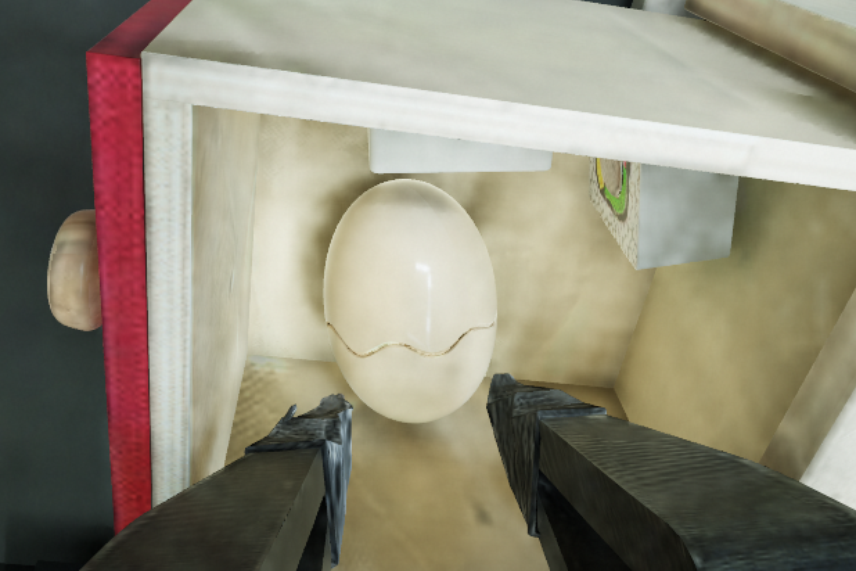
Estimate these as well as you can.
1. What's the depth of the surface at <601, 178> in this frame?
17.6 cm or so.
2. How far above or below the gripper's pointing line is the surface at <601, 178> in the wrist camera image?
Shift 3.2 cm up to line up.
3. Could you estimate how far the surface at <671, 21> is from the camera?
Approximately 16.4 cm.
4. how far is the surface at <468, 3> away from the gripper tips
7.9 cm in a straight line.
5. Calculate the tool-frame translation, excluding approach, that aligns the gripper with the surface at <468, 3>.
The gripper should go 1.2 cm to the right and 7.4 cm up.
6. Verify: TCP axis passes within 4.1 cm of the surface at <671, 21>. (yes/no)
no
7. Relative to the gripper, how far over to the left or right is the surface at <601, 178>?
Best guess: 4.8 cm to the right.
